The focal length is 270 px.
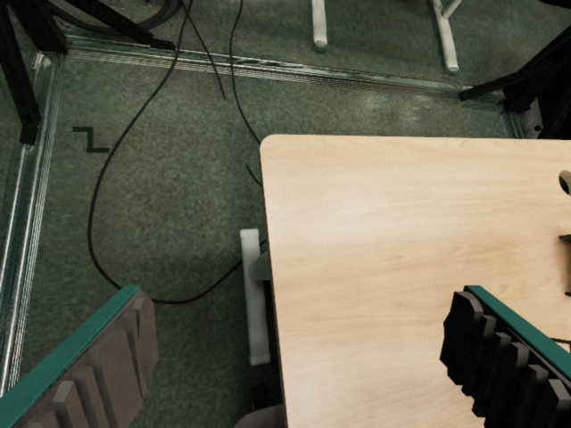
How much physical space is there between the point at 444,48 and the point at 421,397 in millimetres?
1698

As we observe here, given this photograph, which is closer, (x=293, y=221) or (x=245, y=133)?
(x=293, y=221)

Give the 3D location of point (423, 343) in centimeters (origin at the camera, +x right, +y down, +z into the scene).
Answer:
(17.2, 16.2, 33.7)

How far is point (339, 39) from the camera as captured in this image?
129.7cm

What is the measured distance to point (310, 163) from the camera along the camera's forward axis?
362mm

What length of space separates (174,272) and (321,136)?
2.318 feet

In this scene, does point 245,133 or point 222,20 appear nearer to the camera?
point 245,133

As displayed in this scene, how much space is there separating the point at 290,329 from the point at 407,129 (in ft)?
4.042

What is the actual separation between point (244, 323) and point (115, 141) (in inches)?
29.83

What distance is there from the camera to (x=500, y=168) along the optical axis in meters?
0.444

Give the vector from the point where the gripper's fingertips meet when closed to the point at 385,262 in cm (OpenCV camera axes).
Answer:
(12.7, 3.3, 27.8)

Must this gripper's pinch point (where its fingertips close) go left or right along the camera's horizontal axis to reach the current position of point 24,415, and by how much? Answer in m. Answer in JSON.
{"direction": "left", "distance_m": 0.043}

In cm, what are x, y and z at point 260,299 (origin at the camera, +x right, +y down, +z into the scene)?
(-8.2, 27.6, 87.2)

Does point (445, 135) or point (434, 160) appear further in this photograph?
point (445, 135)

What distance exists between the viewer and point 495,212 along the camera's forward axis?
1.370ft

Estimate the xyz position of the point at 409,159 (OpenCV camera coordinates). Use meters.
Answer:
(0.186, -0.082, 0.403)

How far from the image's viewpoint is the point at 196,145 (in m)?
0.992

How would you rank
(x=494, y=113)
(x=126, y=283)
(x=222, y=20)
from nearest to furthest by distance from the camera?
(x=126, y=283) < (x=222, y=20) < (x=494, y=113)

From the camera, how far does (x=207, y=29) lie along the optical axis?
1126 mm

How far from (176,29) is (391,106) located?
0.988m

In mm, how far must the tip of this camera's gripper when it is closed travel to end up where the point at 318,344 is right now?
263

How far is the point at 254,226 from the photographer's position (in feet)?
3.190

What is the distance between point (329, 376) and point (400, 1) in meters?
1.882

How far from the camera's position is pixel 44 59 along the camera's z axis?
884mm

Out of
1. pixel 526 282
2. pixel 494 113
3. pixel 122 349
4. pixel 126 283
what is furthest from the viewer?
pixel 494 113

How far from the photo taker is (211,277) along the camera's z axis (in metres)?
0.893

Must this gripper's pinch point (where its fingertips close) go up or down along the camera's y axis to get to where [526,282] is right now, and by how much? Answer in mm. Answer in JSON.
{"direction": "down", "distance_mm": 70}
